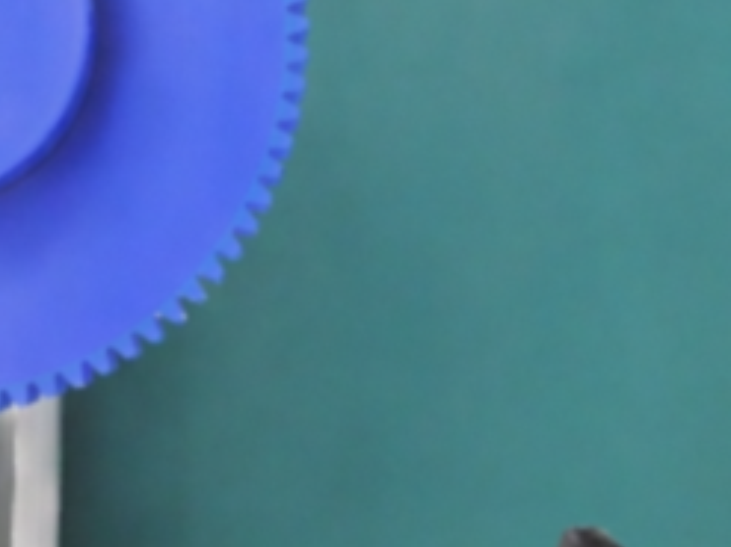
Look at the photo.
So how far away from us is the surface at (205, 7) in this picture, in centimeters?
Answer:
21.2 cm
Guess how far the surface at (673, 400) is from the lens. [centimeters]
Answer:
41.9 cm
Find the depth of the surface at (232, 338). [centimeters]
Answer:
37.9 cm
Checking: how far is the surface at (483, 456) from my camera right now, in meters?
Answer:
0.393 m
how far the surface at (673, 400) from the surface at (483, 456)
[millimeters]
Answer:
67 mm
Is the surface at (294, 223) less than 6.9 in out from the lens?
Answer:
no
